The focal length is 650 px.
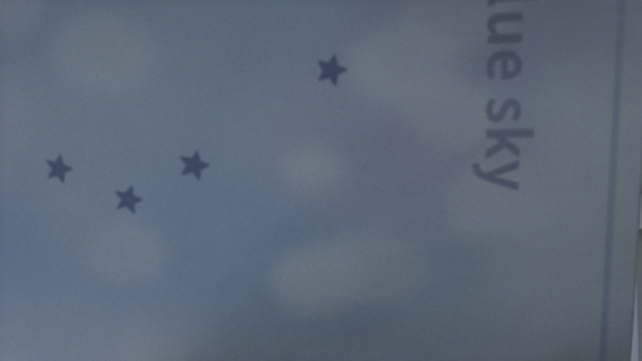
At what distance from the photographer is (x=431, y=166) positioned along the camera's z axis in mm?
114

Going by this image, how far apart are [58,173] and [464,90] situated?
0.250 feet

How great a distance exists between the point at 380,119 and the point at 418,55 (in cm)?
1.3

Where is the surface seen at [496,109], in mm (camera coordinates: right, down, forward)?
(30, -12, 111)

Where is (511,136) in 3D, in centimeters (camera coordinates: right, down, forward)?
(3.3, -0.8, 11.1)

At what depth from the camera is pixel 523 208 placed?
0.373ft

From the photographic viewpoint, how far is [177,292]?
0.12 m

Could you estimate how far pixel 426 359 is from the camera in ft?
0.40

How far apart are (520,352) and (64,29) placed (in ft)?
0.33

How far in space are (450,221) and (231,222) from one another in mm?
40

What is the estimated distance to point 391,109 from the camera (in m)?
0.11

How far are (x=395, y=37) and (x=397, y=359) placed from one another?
0.06 metres

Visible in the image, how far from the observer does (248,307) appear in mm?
123

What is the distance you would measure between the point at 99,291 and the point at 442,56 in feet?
0.26

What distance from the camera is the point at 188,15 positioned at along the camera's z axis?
0.372ft

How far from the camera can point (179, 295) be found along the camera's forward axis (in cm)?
12.4

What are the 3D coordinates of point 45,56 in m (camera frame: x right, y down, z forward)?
(-0.050, -0.022, 0.118)

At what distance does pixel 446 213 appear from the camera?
0.378 feet
